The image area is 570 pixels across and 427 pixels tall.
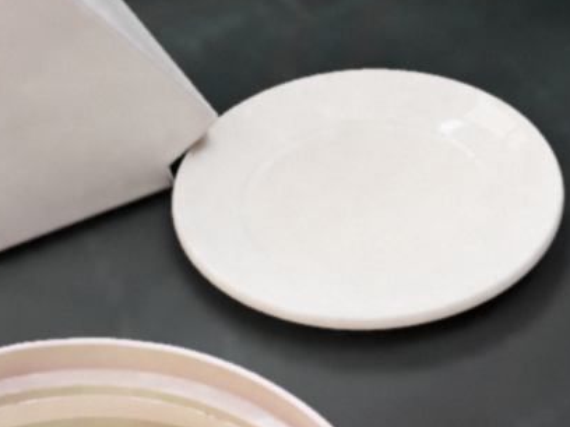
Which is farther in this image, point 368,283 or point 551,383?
point 368,283

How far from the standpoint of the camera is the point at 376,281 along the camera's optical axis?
0.991 ft

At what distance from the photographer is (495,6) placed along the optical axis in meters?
0.398

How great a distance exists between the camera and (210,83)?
37.8cm

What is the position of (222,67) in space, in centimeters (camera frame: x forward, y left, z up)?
(38.4, 1.9, 4.5)

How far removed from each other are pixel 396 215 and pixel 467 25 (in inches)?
3.78

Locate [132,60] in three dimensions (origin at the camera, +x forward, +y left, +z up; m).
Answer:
(0.306, 0.038, 0.038)

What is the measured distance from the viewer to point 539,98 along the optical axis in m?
0.360

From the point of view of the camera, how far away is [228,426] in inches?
8.55

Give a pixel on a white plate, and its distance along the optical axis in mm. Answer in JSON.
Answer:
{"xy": [260, 215], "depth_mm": 324}

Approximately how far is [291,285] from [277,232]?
2.3 centimetres

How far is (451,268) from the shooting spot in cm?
30.2

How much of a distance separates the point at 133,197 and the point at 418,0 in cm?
12.9

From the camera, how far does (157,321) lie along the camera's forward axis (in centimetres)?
30.4

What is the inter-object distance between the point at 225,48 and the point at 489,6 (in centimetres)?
8.6

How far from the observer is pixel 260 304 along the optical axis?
11.46 inches
